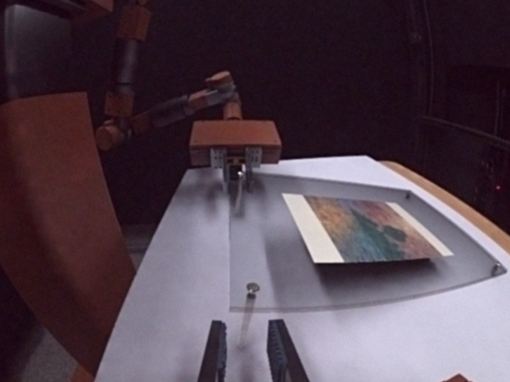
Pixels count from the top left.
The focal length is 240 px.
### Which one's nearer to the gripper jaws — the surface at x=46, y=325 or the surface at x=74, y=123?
The surface at x=74, y=123

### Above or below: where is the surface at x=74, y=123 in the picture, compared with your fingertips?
Above

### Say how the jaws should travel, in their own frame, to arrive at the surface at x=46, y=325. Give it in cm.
28.1 cm left, then 10.2 cm down, then 10.1 cm forward

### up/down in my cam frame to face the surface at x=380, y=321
Down

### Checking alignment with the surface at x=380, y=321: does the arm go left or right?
Right

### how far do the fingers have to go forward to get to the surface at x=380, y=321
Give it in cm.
3.2 cm

